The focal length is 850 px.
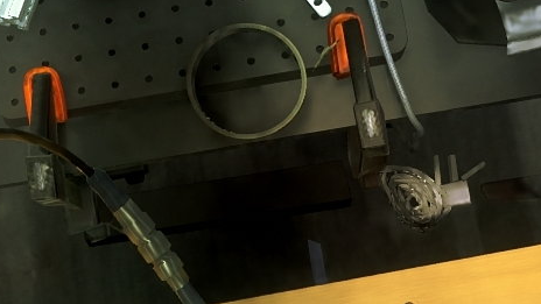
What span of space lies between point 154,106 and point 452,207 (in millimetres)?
891

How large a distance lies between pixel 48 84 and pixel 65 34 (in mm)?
47

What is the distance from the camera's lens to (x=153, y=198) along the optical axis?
1384mm

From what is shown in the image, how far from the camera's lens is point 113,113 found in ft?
2.099

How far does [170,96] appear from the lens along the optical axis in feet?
2.071

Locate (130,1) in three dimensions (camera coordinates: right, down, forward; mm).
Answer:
(-107, -114, 643)

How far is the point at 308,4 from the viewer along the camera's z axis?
628mm

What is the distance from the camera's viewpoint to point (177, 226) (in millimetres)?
1373

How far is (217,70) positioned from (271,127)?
0.190ft

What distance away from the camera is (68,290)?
146.7cm

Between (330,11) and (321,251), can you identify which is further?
(321,251)

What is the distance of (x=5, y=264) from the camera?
148.5 cm

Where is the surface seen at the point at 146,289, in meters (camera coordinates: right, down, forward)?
(-0.213, 0.236, 1.456)

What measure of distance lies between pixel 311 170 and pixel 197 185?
187 mm

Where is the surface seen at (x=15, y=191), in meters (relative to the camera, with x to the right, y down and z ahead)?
(-0.454, 0.071, 1.510)

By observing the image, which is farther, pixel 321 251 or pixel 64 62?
pixel 321 251

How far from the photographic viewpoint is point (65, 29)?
0.643m

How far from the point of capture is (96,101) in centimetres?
62.9

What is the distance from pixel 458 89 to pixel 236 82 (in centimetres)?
16.3

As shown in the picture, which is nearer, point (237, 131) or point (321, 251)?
point (237, 131)

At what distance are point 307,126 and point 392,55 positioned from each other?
0.081 metres
